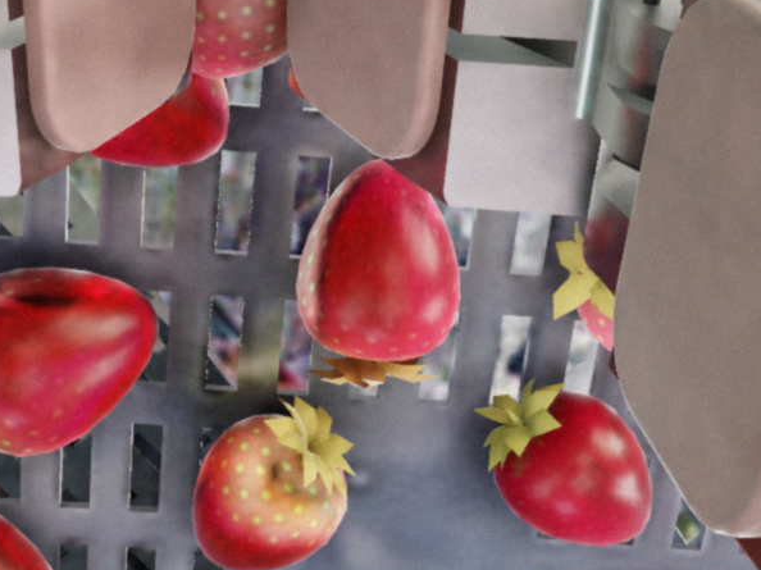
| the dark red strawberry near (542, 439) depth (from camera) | 8 inches. |
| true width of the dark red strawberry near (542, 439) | 1 inch. |
